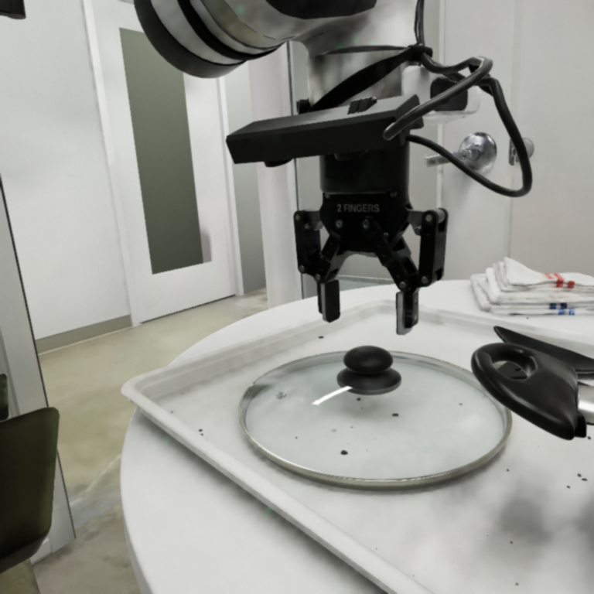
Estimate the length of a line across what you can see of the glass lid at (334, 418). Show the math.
Physical size ≈ 23.4 cm
Endpoints: (238, 418), (511, 418)
Apparent size = 511 - 238 = 273 px
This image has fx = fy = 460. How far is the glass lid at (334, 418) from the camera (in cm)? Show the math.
Depth = focal length × physical size / apparent size = 460 × 23.4 / 273 = 39.4 cm
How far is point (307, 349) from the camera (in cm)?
60.0
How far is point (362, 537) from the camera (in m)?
0.287
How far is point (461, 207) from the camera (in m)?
1.133
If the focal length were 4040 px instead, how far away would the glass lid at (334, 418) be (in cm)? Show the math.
Depth = focal length × physical size / apparent size = 4040 × 23.4 / 273 = 346.3 cm
